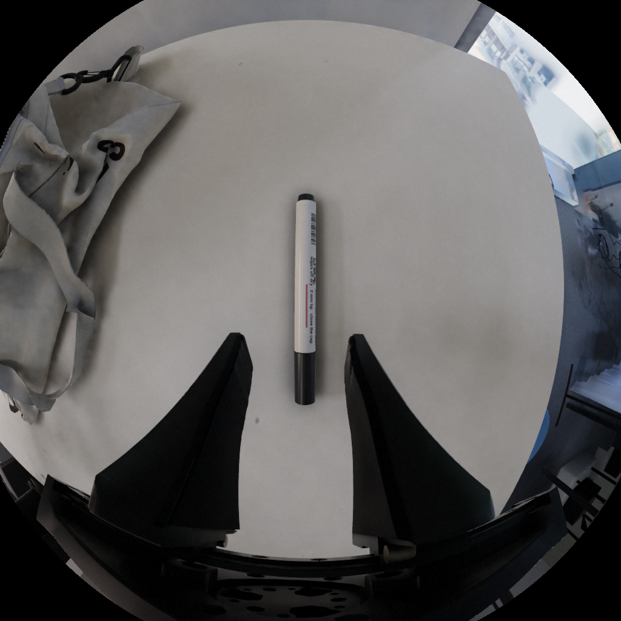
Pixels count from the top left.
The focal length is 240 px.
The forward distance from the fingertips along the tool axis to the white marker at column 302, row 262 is 2.8 inches.
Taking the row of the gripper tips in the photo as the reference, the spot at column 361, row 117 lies above it.
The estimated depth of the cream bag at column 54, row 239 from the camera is 4.3 inches.
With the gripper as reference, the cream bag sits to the left.
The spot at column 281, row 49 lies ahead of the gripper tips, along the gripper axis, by 8.6 inches.
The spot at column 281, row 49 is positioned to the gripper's left.
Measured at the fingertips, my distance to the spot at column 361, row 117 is 7.4 inches.
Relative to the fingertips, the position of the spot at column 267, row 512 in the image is lower.
